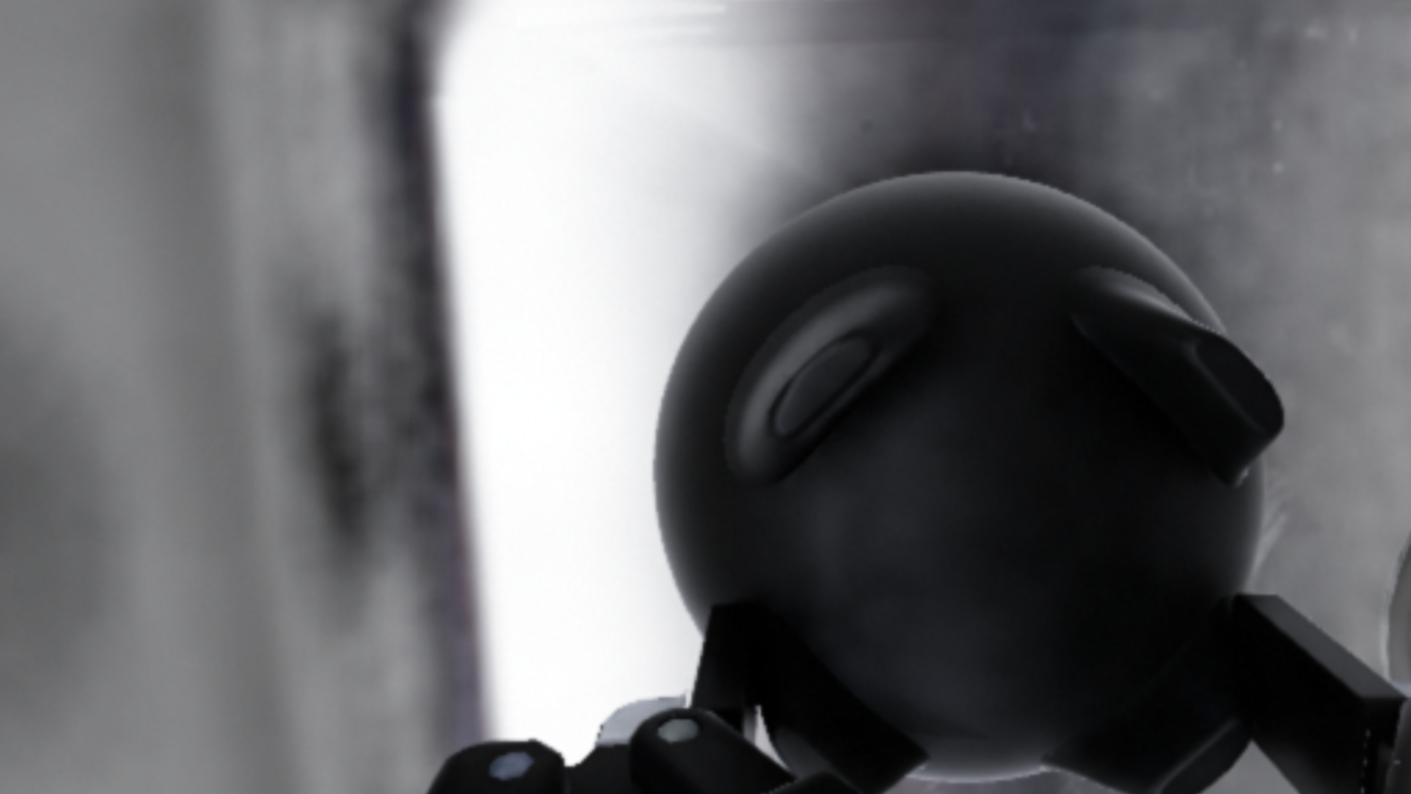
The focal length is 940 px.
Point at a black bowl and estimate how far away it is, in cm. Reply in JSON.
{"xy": [897, 485], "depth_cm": 14.1}
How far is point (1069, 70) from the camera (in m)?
0.189
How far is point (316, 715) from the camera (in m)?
0.184
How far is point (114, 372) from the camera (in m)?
0.138
